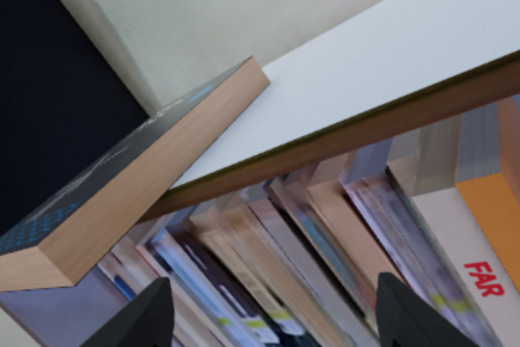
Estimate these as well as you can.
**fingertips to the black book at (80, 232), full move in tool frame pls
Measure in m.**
The TCP reaches the black book at (80, 232) after a tool-frame translation of 0.095 metres left, 0.048 metres down and 0.089 metres forward.

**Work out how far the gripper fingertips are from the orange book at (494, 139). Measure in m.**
Distance from the fingertips to the orange book at (494, 139): 0.184 metres.

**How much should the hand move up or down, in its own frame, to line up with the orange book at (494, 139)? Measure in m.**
The gripper's vertical error to the orange book at (494, 139), expressed in its own frame, is 0.020 metres down.

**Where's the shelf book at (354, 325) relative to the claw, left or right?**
From the hand's current position, the shelf book at (354, 325) is to the right.

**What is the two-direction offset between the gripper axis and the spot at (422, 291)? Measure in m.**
The sideways and vertical offset from the gripper's axis to the spot at (422, 291) is 0.124 metres right and 0.182 metres down.

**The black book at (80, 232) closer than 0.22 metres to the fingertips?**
Yes.

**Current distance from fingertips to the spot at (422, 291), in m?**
The Euclidean distance from the gripper fingertips to the spot at (422, 291) is 0.287 metres.

